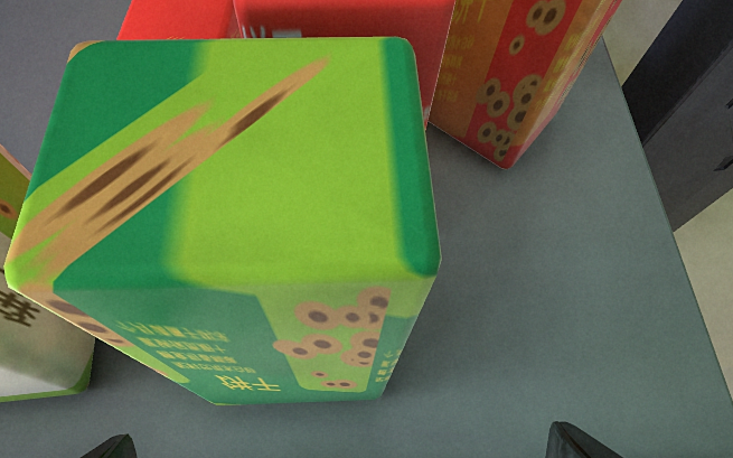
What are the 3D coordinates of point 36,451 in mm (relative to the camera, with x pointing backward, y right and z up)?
(-149, -100, -67)

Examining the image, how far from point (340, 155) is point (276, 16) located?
39 mm

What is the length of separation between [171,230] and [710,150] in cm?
27.4

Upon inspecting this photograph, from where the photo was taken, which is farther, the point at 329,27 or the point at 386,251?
the point at 329,27

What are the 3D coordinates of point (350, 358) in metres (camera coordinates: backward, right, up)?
(-0.102, -0.003, -0.027)

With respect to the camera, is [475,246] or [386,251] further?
[475,246]

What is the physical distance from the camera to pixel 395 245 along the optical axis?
0.062m

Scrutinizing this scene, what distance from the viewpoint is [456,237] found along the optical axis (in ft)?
0.613

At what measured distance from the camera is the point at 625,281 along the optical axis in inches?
7.16

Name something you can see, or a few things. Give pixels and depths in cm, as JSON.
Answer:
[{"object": "green biscuit box", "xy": [149, 220], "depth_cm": 6.2}]

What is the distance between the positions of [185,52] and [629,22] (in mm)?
539

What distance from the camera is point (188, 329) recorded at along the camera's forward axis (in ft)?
0.254

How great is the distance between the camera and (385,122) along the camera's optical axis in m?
0.071

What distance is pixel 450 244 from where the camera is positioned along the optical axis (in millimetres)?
186

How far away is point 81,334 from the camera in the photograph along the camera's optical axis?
0.504 ft

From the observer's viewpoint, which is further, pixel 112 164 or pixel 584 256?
pixel 584 256

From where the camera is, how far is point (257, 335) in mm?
82

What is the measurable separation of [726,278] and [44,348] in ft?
1.407
